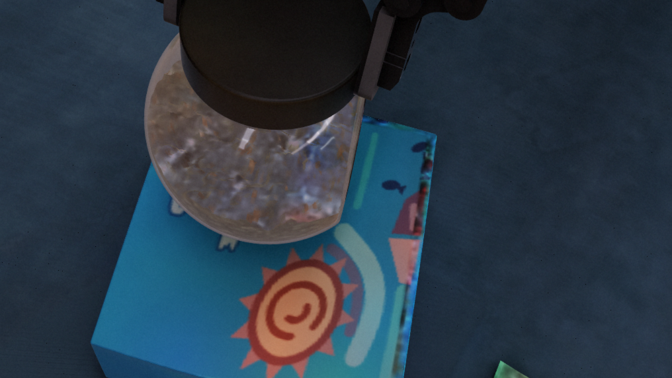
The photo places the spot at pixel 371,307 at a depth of 37.6 cm.
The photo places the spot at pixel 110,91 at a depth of 48.2 cm.
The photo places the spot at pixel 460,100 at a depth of 50.5 cm.
